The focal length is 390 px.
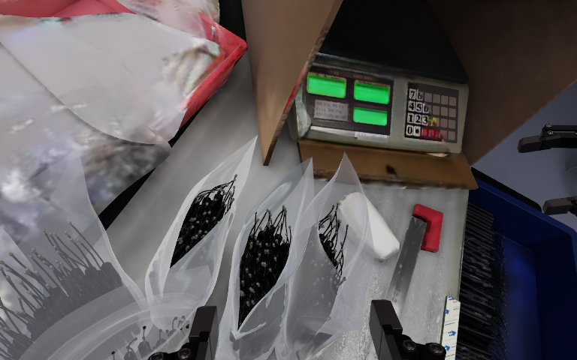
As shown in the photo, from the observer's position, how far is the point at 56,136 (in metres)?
0.410

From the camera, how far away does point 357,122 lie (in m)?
0.626

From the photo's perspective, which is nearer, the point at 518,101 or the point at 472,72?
the point at 518,101

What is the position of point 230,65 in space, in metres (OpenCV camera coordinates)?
(-0.083, -0.164, 0.562)

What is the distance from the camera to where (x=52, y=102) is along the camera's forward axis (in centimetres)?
42.6

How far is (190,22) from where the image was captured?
56.8 centimetres

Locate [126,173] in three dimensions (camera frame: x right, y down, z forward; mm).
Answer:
(-173, -7, 418)

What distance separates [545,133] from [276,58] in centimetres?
32.4

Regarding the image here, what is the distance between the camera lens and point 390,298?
0.528m

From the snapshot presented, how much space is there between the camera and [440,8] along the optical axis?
842 mm

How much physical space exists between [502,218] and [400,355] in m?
0.830

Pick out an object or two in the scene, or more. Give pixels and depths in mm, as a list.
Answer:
- black rods (473, 266): 755 mm
- red plastic holder (423, 213): 618 mm
- filled plastic bag (258, 318): 284 mm
- red plastic basket (196, 98): 510 mm

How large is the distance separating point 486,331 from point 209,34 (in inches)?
26.65

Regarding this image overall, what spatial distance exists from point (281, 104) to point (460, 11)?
0.527 metres

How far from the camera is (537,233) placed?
856 mm

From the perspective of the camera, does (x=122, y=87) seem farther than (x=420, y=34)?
No

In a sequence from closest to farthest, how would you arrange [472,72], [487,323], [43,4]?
[43,4], [487,323], [472,72]

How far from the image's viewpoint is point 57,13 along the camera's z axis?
23.76 inches
